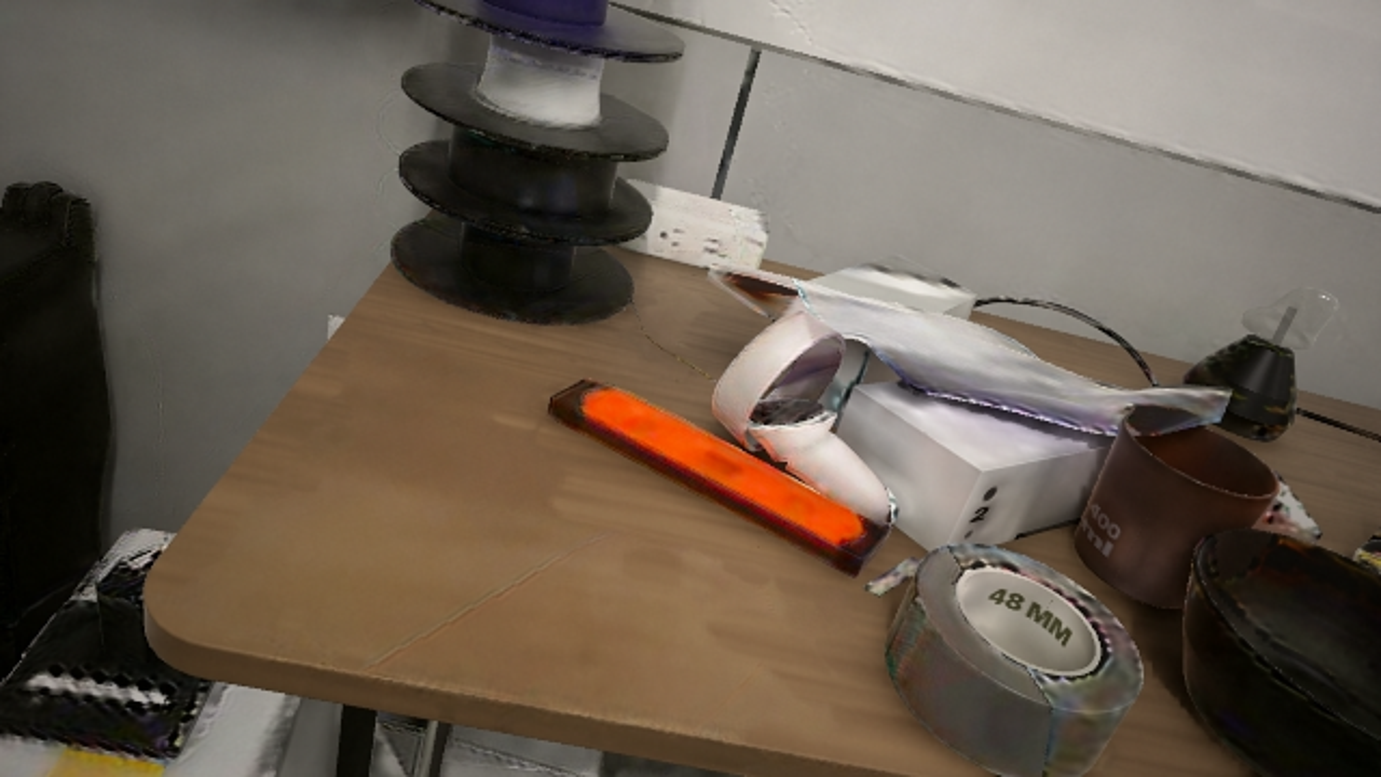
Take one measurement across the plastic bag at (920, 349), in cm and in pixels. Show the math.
True span ≈ 30.8 cm
Edge pixels: (749, 307), (1211, 422)
Span in pixels = √((1211 − 749)² + (422 − 307)²) = 476 px
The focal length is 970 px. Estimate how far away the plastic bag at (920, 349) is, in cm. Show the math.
Distance from the camera = focal length × true span ÷ span in pixels = 970 × 30.8 ÷ 476 = 62.8 cm
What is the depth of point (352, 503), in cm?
50.3
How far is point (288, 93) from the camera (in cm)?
93.3
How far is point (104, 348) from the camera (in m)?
1.070
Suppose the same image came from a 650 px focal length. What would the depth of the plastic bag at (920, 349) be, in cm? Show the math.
Distance from the camera = focal length × true span ÷ span in pixels = 650 × 30.8 ÷ 476 = 42.1 cm
